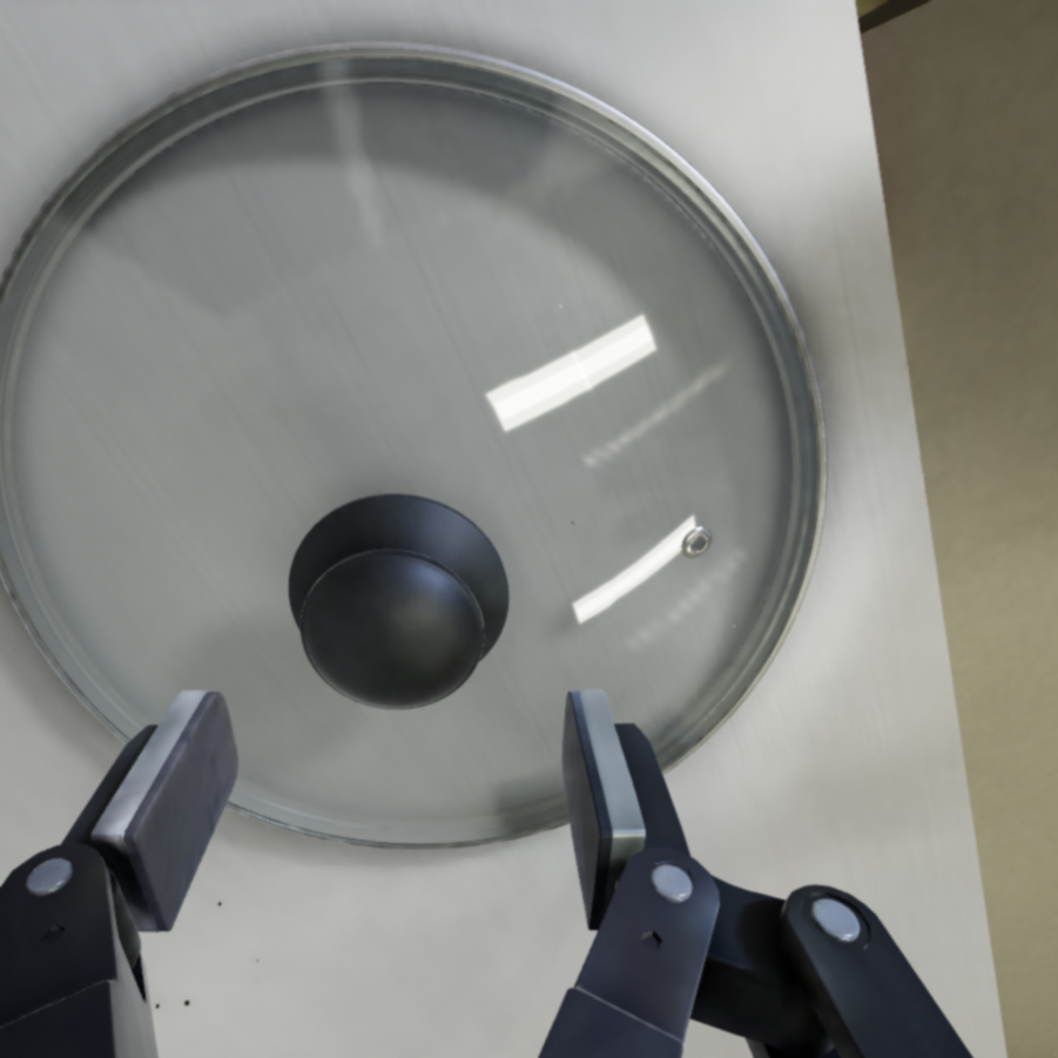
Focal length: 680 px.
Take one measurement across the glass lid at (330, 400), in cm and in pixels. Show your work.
True span: about 23.7 cm
Edges: (35, 216), (765, 672)
Span in pixels = sqrt((765 - 35)^2 + (672 - 216)^2) = 861 px
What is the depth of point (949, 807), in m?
0.270
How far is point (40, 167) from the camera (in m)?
0.165
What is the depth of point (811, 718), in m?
0.248
